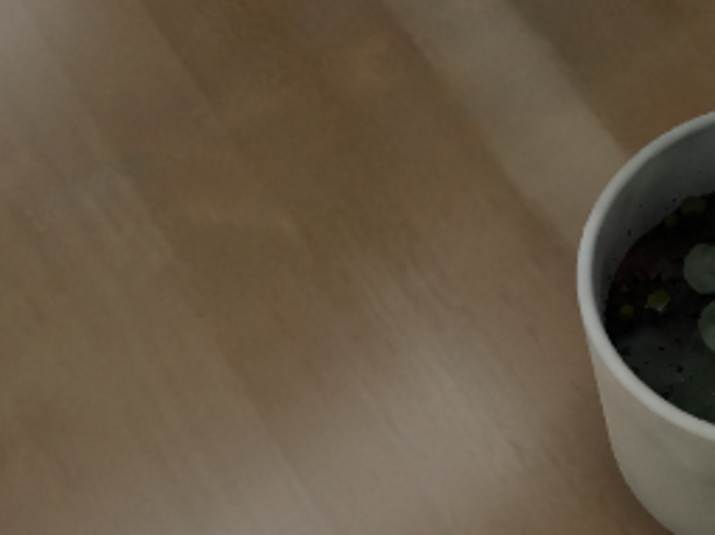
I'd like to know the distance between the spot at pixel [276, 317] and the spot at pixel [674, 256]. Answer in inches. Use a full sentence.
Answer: Going straight from the spot at pixel [276, 317] to the spot at pixel [674, 256] covers 4.0 in.
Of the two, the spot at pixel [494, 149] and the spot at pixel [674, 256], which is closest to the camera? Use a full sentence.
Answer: Checking the spot at pixel [494, 149] against the spot at pixel [674, 256], the one with less depth is the spot at pixel [674, 256].
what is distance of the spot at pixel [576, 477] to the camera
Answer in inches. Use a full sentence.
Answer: Looking through the camera, the spot at pixel [576, 477] is about 15.3 in away.
